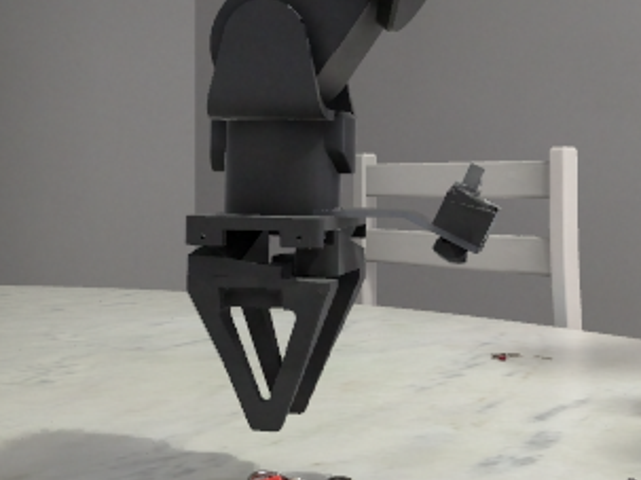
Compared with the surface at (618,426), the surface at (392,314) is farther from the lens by 66.8 cm.
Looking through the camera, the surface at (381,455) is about 69.4 cm away.
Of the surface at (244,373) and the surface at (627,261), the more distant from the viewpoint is the surface at (627,261).
